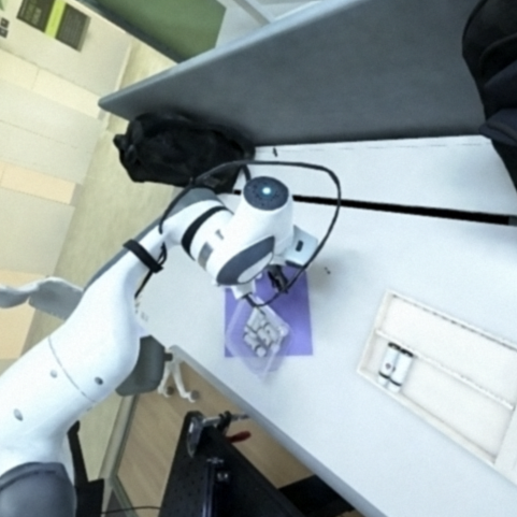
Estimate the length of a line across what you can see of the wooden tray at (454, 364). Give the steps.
True size ≈ 18.4 cm
Opposite edges: (435, 427), (479, 327)
Size in the image = √((479 − 435)² + (427 − 327)²) = 109 px
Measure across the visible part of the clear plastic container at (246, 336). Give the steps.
True size ≈ 18.2 cm
Opposite edges: (232, 315), (281, 363)
Size in the image = √((281 − 232)² + (363 − 315)²) = 69 px
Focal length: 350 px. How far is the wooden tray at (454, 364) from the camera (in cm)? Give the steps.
Distance = focal length × true size / size in the image = 350 × 18.4 / 109 = 59.1 cm
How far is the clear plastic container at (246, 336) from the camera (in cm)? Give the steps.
Distance = focal length × true size / size in the image = 350 × 18.2 / 69 = 92.3 cm
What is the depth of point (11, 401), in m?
0.396
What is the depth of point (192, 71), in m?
0.779
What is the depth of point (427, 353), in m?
0.649
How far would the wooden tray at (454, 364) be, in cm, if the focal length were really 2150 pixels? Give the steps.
Distance = focal length × true size / size in the image = 2150 × 18.4 / 109 = 362.9 cm
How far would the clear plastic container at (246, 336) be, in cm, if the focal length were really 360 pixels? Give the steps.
Distance = focal length × true size / size in the image = 360 × 18.2 / 69 = 95.0 cm
